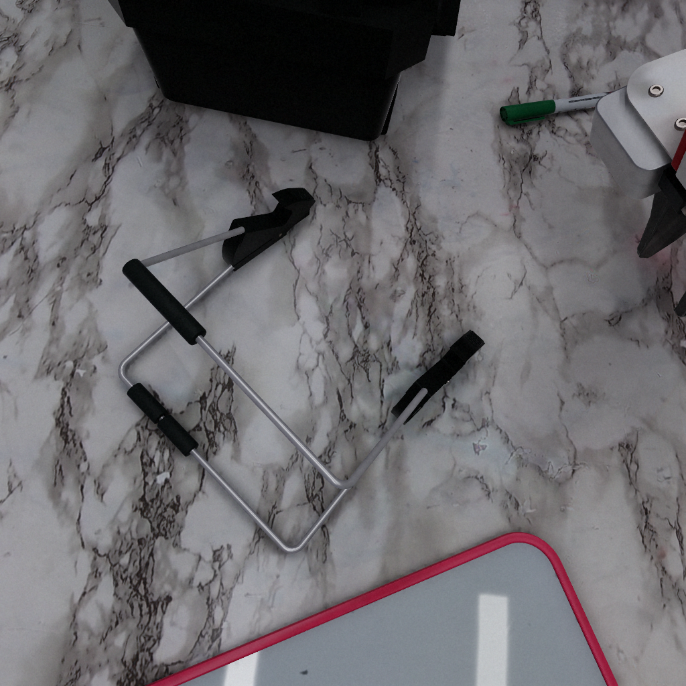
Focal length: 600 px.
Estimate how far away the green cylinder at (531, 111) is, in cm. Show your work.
Actual size ≈ 4.2 cm
Opposite edges: (501, 116), (555, 108)
Size in pixels = √((555 - 501)² + (116 - 108)²) = 55 px
Distance from the camera = focal length × actual size / size in pixels = 600 × 4.2 / 55 = 45.8 cm
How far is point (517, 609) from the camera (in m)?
0.349
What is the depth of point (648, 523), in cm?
37.6
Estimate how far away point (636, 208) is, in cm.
45.3
